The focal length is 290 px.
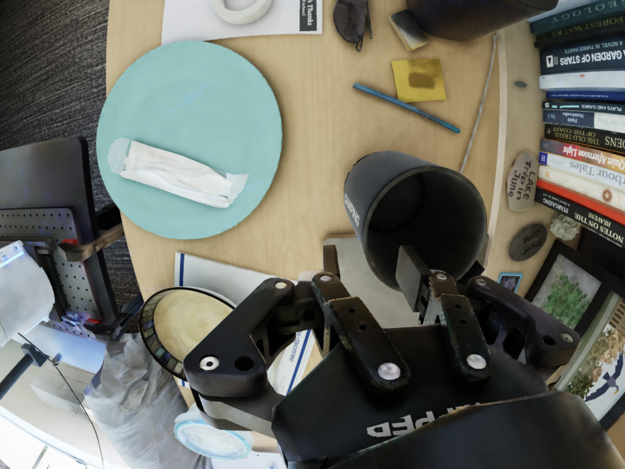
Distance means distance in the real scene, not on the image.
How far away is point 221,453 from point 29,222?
0.63 metres

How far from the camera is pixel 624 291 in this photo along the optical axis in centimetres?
21.8

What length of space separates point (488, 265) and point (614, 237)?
20.9cm

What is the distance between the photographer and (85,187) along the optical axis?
376 mm

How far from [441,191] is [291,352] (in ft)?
1.15

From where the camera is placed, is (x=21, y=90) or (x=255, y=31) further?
(x=21, y=90)

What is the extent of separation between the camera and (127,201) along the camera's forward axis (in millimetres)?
362

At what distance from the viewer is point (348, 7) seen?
0.27 m

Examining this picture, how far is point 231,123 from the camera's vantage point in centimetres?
33.7

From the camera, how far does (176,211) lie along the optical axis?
0.37 meters

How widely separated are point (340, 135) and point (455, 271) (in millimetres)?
215

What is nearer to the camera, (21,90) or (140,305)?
(140,305)

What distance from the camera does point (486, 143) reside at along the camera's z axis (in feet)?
1.14

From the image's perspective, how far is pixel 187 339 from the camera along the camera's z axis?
1.459 feet

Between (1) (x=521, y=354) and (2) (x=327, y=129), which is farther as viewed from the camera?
(2) (x=327, y=129)

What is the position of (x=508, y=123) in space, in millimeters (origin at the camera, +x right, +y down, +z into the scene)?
(269, -153, 319)

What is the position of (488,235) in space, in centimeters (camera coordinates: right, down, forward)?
(26.0, 0.1, 37.8)
